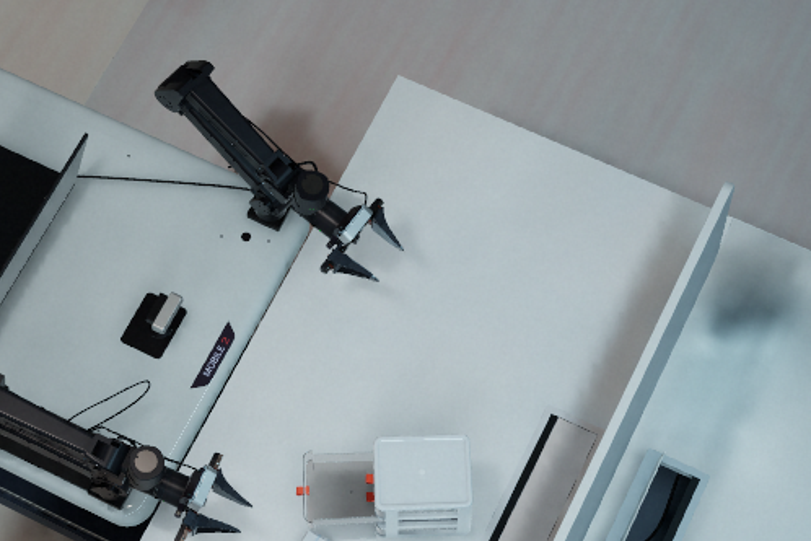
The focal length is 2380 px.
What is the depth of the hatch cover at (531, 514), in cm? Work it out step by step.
Real size ≈ 7.5 cm
Edge pixels: (514, 506), (553, 525)
Apparent size = √((553 - 514)² + (525 - 506)²) = 43 px
Depth = focal length × real size / apparent size = 2380 × 7.5 / 43 = 415.1 cm
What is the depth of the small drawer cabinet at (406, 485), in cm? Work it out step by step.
Real size ≈ 31.4 cm
Edge pixels: (296, 489), (472, 484)
Apparent size = √((472 - 296)² + (489 - 484)²) = 176 px
Depth = focal length × real size / apparent size = 2380 × 31.4 / 176 = 424.6 cm
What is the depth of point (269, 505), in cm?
421.4
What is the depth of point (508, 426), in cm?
426.9
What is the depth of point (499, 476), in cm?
422.6
